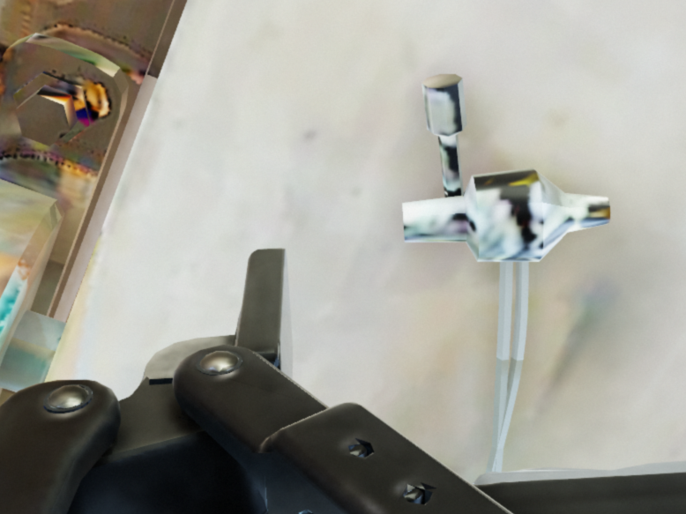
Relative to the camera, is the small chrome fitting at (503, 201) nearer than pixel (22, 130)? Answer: yes
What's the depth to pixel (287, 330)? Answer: 150 mm
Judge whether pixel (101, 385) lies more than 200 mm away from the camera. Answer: no
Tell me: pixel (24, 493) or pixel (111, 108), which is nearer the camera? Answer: pixel (24, 493)
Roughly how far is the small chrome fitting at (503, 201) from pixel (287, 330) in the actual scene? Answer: 92 mm
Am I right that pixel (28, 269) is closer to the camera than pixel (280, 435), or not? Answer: no
